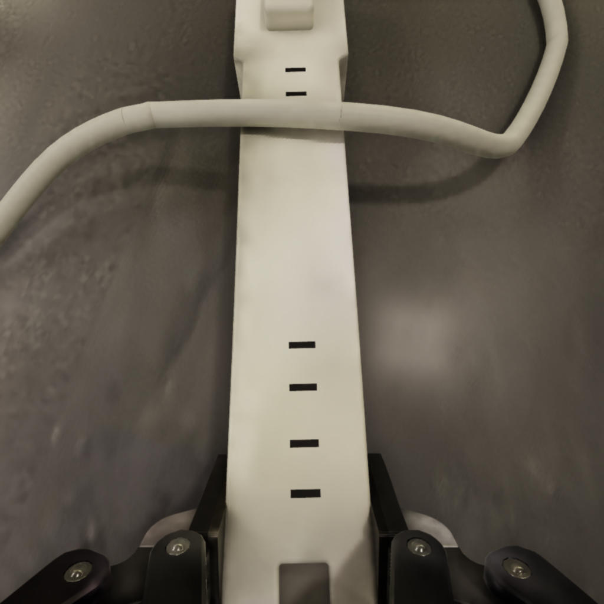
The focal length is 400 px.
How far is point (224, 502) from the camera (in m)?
0.11
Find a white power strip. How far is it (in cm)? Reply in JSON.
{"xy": [311, 312], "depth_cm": 12.3}
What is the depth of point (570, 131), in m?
0.19
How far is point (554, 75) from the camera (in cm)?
18.3
